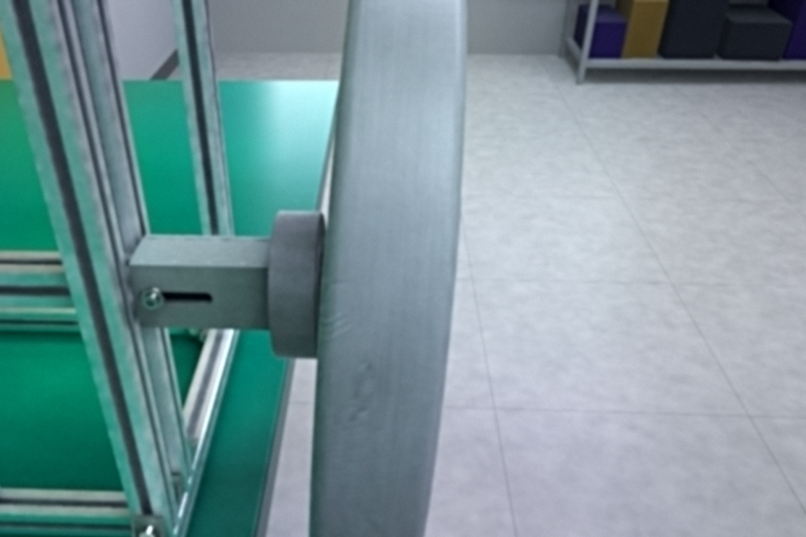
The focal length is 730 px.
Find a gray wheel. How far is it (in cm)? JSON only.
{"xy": [351, 526], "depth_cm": 21.7}
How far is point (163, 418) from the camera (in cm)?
40.8
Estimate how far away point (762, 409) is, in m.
1.76
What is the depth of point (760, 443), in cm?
167.1
